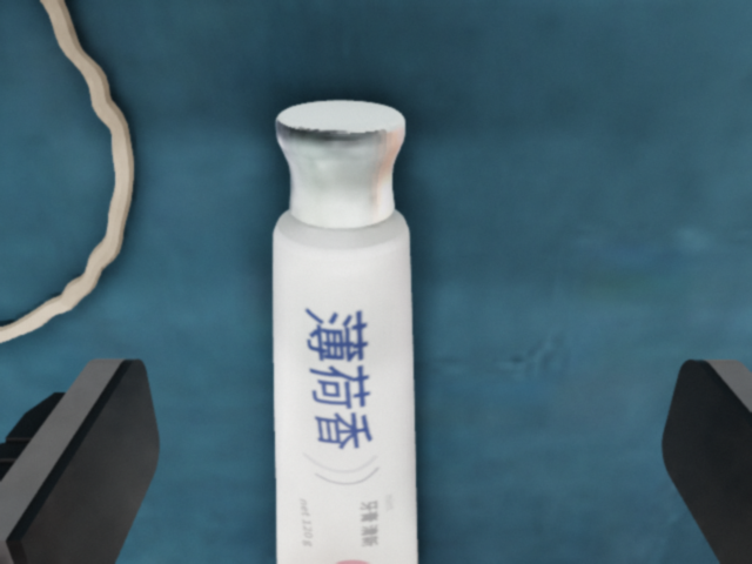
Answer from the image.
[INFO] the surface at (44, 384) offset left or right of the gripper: Left 4 in
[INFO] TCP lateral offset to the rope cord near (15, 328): Left 4 in
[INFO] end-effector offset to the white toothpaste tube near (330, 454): Left 1 in, down 2 in, forward 2 in
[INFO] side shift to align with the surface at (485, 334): Right 1 in
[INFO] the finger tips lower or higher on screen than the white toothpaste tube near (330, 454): Higher
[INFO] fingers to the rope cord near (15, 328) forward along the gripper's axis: 3 in
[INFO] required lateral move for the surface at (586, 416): Right
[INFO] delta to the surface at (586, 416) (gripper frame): Right 2 in, down 3 in, forward 3 in
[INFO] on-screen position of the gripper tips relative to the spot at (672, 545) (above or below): Above
